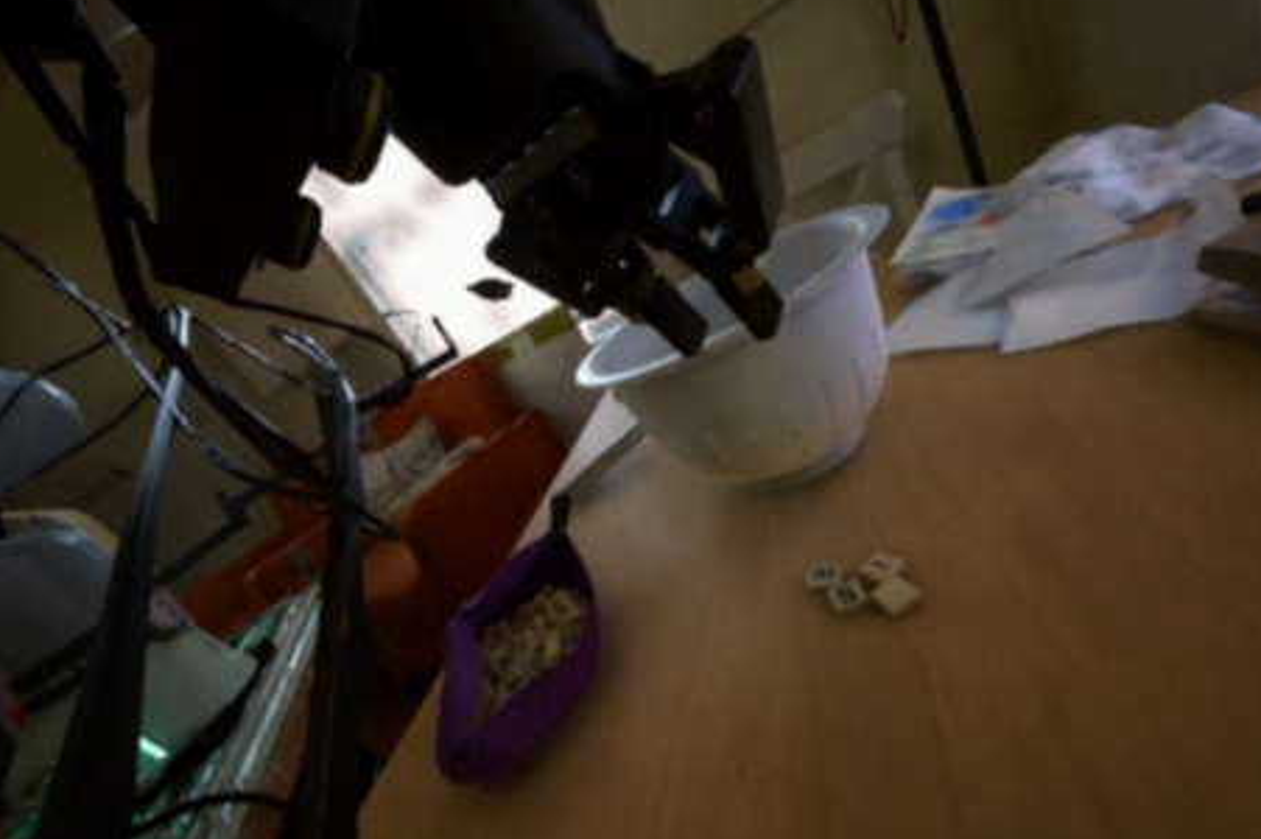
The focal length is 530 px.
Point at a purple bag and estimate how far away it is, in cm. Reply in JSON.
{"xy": [479, 753], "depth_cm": 30.5}
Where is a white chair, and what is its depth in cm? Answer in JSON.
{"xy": [868, 121], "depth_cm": 111.0}
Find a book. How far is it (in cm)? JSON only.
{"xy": [954, 219], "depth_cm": 65.2}
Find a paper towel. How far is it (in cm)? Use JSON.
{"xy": [1097, 292], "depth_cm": 42.9}
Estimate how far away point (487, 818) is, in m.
0.315
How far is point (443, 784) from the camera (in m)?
0.357
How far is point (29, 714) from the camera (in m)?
0.473
